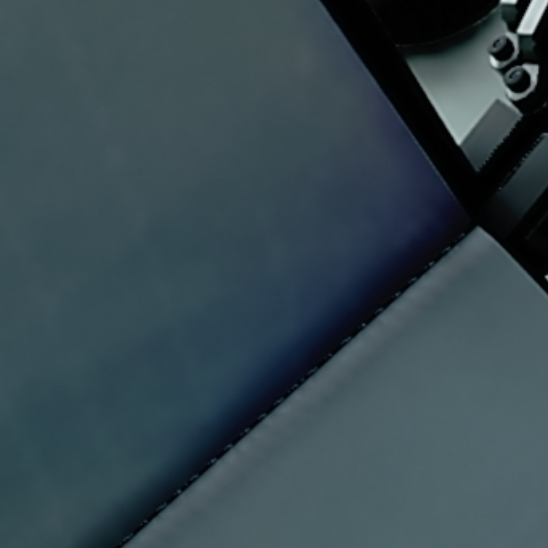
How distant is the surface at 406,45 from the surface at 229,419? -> Around 33.7 cm.
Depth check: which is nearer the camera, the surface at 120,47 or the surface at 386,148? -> The surface at 120,47.
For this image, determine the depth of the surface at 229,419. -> Around 29.5 cm.
